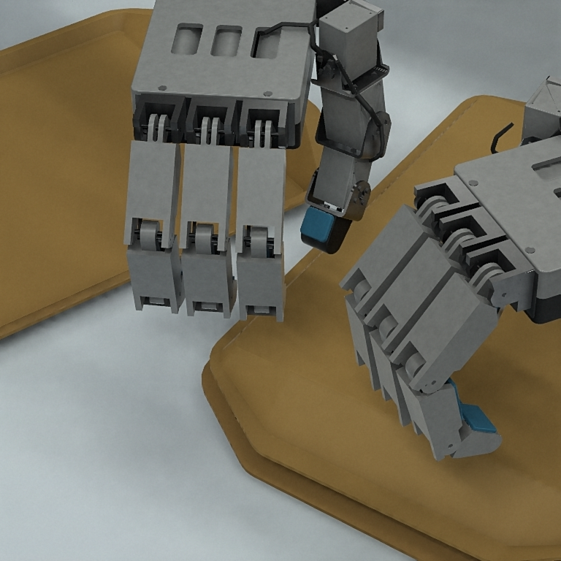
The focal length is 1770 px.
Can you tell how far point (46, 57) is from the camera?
Point (46, 57) lies at roughly 1.498 m from the camera.
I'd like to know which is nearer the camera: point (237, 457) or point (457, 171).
Between point (237, 457) and point (457, 171), the one more in the foreground is point (457, 171).
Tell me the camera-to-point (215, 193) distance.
Point (215, 193) is at a depth of 1.024 m.
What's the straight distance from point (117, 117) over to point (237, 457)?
Between point (117, 117) and point (237, 457), the distance is 0.392 m.
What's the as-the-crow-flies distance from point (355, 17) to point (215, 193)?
The actual distance between point (355, 17) and point (215, 193) is close to 0.150 m.
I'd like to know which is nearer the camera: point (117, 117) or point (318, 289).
Of the two, point (117, 117) and point (318, 289), the one nearest the camera is point (318, 289).
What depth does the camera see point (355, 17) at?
Point (355, 17) is at a depth of 1.083 m.
